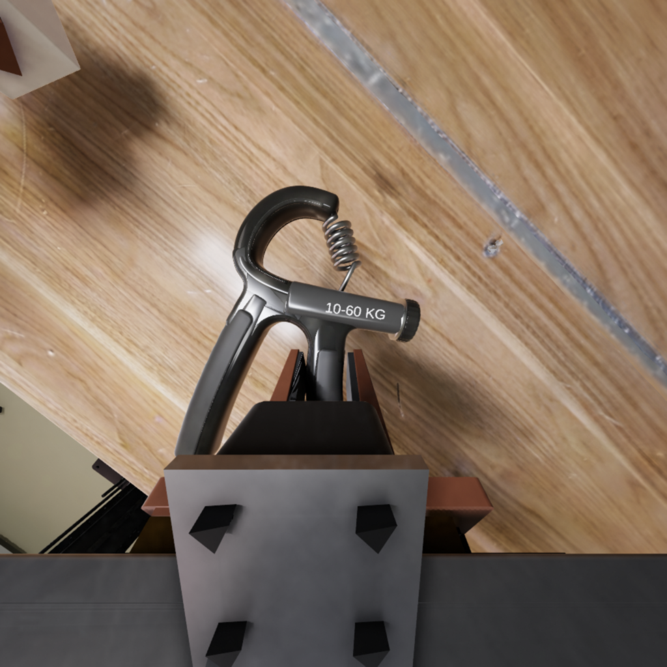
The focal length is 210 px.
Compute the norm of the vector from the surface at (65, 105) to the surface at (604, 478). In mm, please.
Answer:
My estimate is 651 millimeters.
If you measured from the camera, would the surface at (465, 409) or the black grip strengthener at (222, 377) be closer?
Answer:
The black grip strengthener at (222, 377).
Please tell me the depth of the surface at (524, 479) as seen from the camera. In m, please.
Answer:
Looks like 0.23 meters.
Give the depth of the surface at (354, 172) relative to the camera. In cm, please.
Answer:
Around 19 centimeters.
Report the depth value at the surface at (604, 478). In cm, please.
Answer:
Its depth is about 23 centimeters.
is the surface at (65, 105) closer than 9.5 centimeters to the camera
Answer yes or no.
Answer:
no
